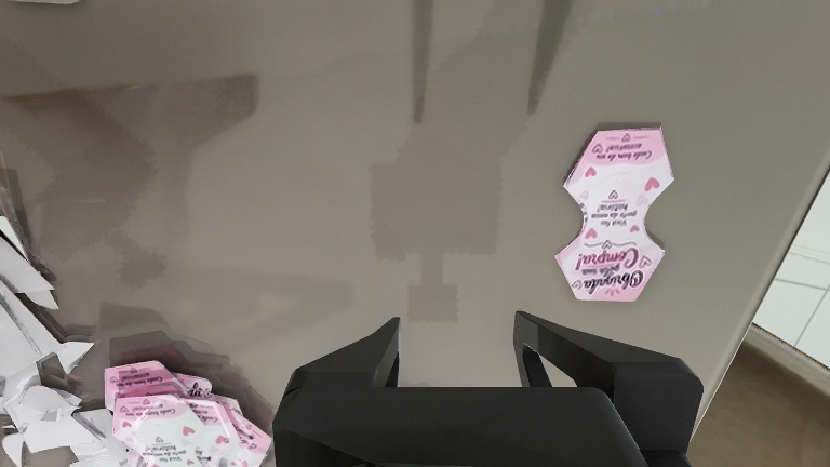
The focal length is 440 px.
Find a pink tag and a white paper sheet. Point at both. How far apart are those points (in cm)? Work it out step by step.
Pink tag: pixel (133, 423), depth ≈ 22.9 cm
White paper sheet: pixel (18, 309), depth ≈ 21.7 cm
Difference in the image plane ≈ 7.9 cm
Depth difference = 22.9 - 21.7 = 1.2 cm
Total distance = sqrt(difference in the image plane^2 + depth difference^2) = sqrt(7.9^2 + 1.2^2) = 8.0 cm
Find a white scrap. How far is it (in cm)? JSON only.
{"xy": [14, 279], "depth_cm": 21.4}
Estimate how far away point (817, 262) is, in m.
1.126
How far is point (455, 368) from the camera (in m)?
0.234
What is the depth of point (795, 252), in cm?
111.7
